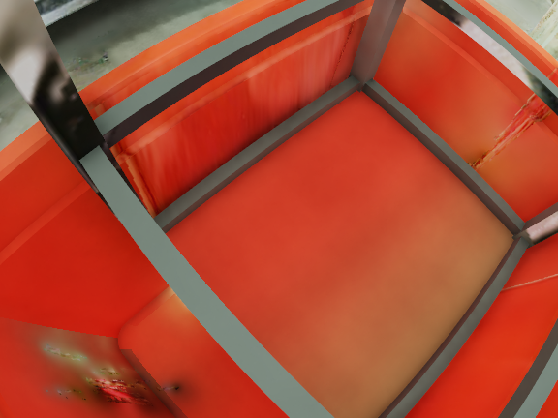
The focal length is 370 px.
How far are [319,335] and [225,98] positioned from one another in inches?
10.30

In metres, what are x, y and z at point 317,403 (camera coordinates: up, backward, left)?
(-0.099, -0.169, -0.018)

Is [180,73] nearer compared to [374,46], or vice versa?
[180,73]

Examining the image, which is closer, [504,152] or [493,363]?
[493,363]

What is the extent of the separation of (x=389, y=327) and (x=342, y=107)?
11.56 inches

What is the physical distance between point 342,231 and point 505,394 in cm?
24.9

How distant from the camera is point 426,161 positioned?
469 mm

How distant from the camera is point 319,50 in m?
0.41

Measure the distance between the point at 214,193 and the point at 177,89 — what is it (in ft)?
0.63

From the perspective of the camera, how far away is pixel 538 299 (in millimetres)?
324

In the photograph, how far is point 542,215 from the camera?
15.08 inches

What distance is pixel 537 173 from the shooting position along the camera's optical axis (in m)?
0.41

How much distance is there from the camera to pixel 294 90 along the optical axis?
43.2cm

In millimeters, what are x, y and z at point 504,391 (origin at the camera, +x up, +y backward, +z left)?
(-164, -259, -199)

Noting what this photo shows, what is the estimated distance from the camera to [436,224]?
1.421 ft

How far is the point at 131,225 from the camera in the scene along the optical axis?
199 millimetres

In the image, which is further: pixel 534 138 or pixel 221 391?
pixel 221 391

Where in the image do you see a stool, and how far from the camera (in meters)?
(280,267), 0.400 meters
